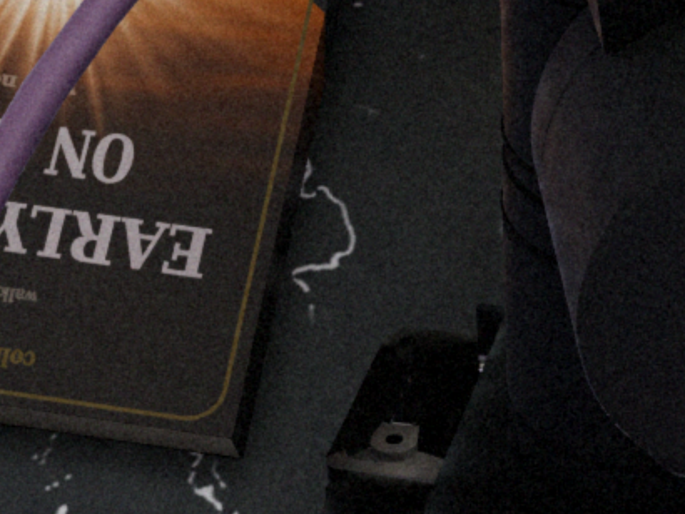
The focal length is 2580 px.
pixel column 513, row 247 ↔ pixel column 421, row 10 distance (millimetres)	242
lens-to-pixel column 513, row 247 distance (millimetres)	423
far object pixel column 455, row 379 vs pixel column 421, row 10	pixel column 421, row 10
depth to pixel column 465, row 311 (millimetres)	624
true distance pixel column 465, row 311 to pixel column 213, row 211 (millimetres)	65
camera-to-pixel column 213, row 211 distance (millimetres)	624
pixel column 231, row 37 depth value (millimetres)	642
